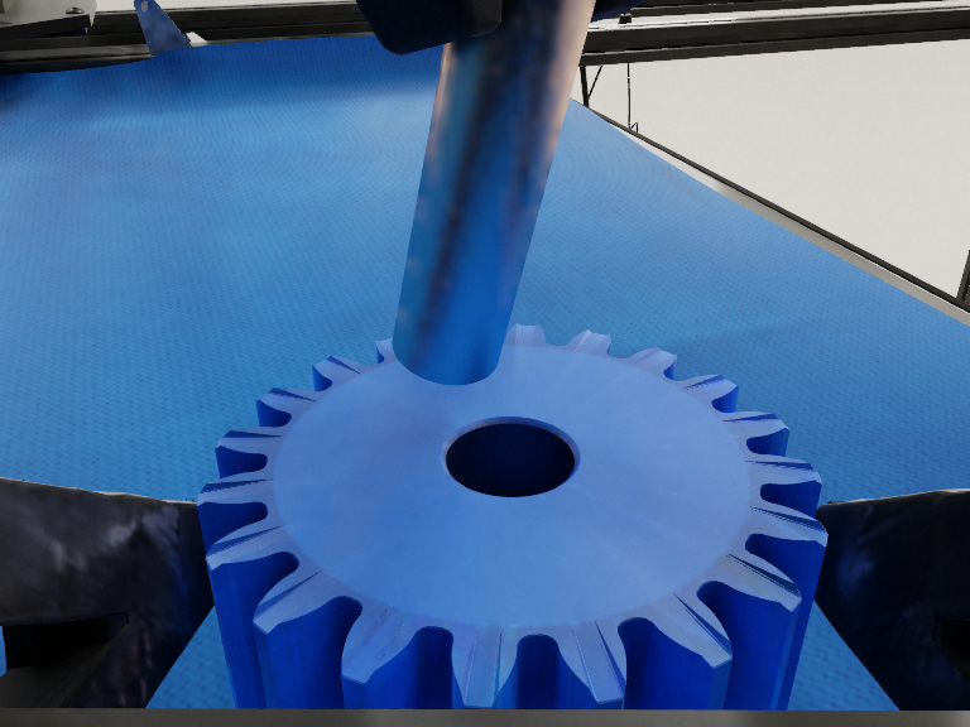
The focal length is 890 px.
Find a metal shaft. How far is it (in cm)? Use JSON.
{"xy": [447, 288], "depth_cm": 8.7}
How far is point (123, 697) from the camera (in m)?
0.09
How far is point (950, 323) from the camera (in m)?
0.23
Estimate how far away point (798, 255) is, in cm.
26.8
